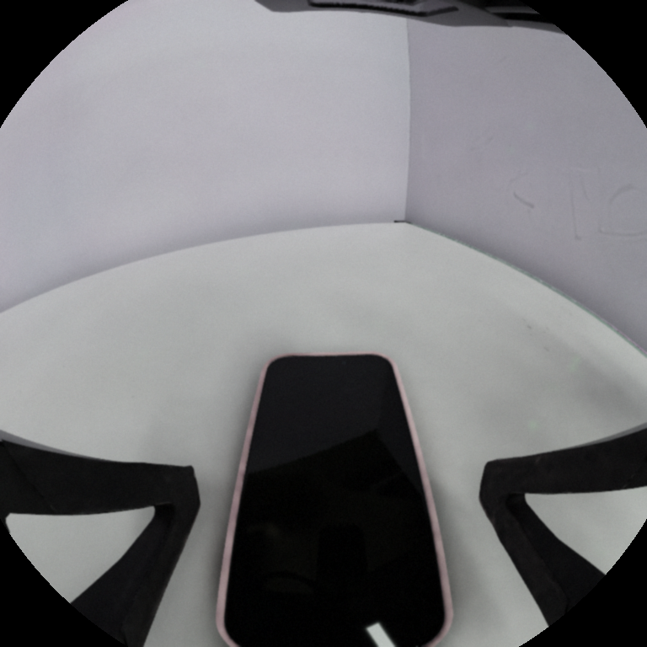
Q1. Check which of the pink phone case at x=435, y=521 and the spot at pixel x=417, y=318 is farther from the camera.
A1. spot at pixel x=417, y=318

Q2. Depth of the black phone at x=364, y=564 from the viewer? Answer in inches. Digits only.
A2. 2.3

Q3. For the spot at pixel x=33, y=321 and the spot at pixel x=314, y=445, how much farther from the camera is the first? Answer in inches. Digits only.
A3. 4.4

